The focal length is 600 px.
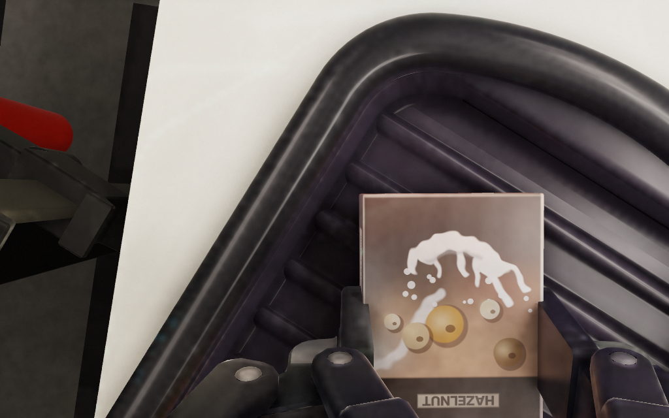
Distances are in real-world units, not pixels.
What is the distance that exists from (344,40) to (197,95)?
48 mm

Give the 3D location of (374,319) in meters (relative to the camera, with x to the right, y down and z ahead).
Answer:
(0.010, 0.028, 0.155)

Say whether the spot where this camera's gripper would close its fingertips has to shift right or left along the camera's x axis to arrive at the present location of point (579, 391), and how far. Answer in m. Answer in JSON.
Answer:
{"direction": "right", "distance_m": 0.023}

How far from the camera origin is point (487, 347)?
0.155m

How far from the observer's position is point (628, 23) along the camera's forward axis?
183 mm

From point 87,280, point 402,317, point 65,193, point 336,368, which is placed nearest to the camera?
point 336,368

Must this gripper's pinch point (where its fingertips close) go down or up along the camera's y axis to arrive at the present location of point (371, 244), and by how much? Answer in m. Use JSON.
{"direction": "up", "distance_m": 0.021}

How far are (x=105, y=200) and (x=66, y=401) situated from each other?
91.6 centimetres

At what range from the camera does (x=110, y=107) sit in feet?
3.190

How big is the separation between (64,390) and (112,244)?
0.877 meters

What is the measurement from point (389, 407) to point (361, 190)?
0.302 feet

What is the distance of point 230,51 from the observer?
187 mm

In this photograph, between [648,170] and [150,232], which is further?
[150,232]

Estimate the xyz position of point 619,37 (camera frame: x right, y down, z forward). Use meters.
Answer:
(0.087, -0.052, 0.183)

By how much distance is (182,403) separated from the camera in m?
0.109

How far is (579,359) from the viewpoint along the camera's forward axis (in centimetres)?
13.1

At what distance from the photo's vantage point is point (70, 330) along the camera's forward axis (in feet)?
3.241

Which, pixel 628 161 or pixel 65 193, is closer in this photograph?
pixel 628 161

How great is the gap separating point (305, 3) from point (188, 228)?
7.8cm

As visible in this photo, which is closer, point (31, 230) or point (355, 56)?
point (355, 56)

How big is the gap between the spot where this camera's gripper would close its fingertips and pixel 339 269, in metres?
0.034

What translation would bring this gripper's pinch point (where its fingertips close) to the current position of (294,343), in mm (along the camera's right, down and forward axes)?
(-43, 11, 13)

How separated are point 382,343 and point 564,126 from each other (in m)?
0.076

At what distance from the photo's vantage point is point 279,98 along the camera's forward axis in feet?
0.613

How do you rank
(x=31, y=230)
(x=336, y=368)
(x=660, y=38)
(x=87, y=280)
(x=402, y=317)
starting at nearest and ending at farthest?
(x=336, y=368), (x=402, y=317), (x=660, y=38), (x=31, y=230), (x=87, y=280)

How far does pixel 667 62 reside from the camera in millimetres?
183

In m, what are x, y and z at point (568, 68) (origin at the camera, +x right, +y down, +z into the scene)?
(0.060, -0.036, 0.154)
